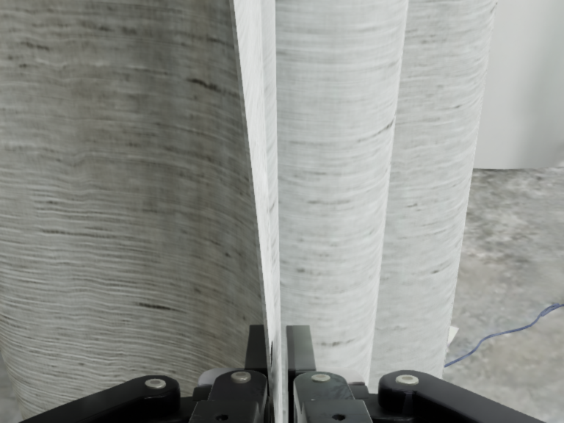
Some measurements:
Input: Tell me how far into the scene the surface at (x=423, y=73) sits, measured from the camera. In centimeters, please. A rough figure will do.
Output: The surface at (x=423, y=73) sits about 33 centimetres away.
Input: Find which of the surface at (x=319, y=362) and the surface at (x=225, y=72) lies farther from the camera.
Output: The surface at (x=319, y=362) is more distant.
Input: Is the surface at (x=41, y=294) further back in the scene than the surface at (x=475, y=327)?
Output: no
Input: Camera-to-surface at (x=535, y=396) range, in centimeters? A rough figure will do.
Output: 164 centimetres or so.
